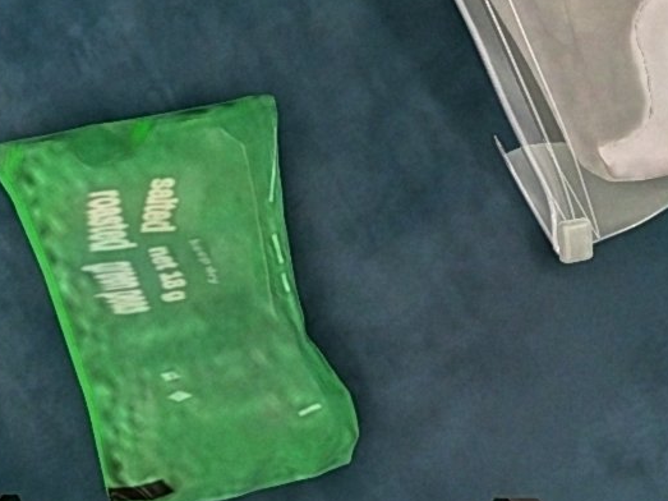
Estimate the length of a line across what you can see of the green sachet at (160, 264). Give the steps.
Physical size: about 9.8 cm
Edge pixels: (123, 120), (222, 500)
Apparent size = sqrt((222 - 123)^2 + (500 - 120)^2) = 393 px
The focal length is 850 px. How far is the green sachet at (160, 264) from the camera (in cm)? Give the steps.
Distance from the camera = focal length * physical size / apparent size = 850 * 9.8 / 393 = 21.2 cm
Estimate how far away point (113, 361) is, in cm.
20.8
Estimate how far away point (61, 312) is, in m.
0.211
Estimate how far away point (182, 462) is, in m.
0.212
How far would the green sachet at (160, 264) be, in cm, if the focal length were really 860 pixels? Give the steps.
Distance from the camera = focal length * physical size / apparent size = 860 * 9.8 / 393 = 21.4 cm
